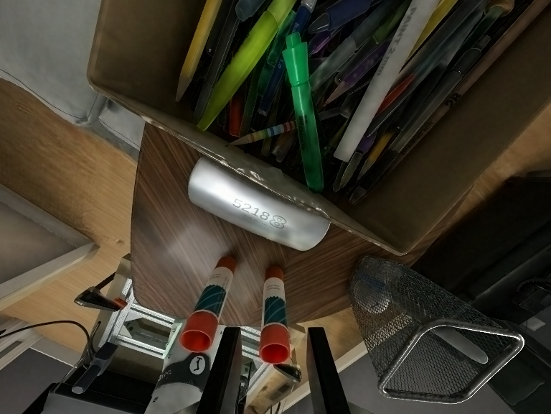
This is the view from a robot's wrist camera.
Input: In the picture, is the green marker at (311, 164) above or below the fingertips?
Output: above
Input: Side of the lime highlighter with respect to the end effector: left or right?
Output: left
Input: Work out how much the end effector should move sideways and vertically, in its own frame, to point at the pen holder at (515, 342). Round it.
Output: right: 20 centimeters / down: 6 centimeters
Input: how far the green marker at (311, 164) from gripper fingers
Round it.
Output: 13 centimeters
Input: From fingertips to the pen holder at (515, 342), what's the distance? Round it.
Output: 22 centimeters
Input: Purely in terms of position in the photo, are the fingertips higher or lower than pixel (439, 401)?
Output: higher
